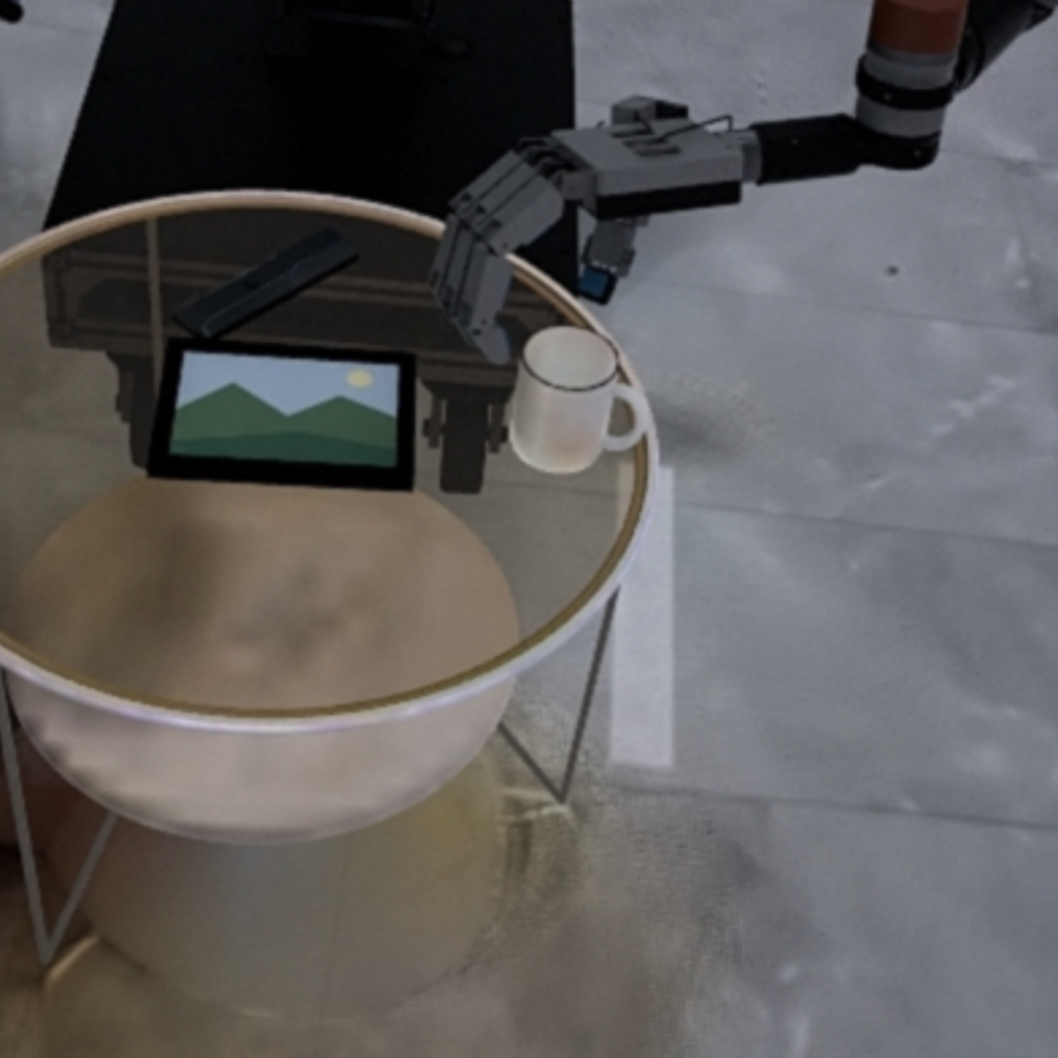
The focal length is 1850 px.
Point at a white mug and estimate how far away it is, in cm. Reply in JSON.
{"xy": [578, 403], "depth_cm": 144.0}
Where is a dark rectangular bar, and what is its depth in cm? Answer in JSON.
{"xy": [284, 268], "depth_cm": 159.5}
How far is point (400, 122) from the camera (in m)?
1.980
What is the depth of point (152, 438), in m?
1.434
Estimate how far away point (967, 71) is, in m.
1.418
